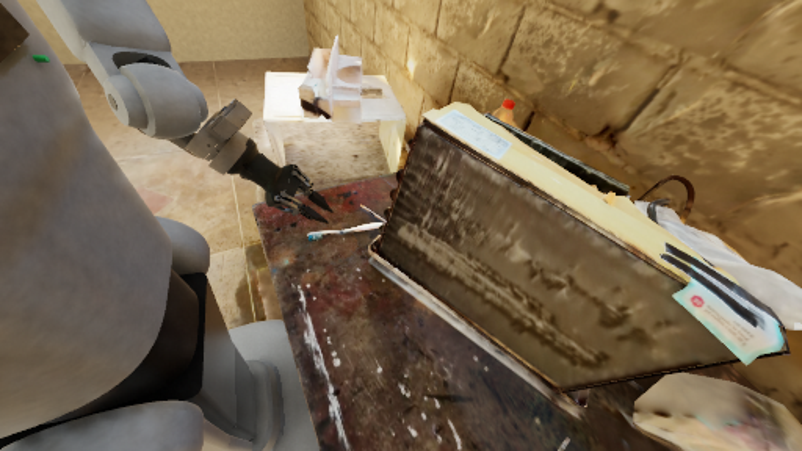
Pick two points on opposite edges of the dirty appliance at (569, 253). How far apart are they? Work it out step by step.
Real span ≈ 39.5 cm
Edge pixels: (499, 350), (623, 181)
Apparent span = sqrt((623 - 499)^2 + (350 - 181)^2) = 210 px
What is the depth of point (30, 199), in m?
0.116
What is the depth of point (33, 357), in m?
0.131
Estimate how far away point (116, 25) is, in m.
0.323
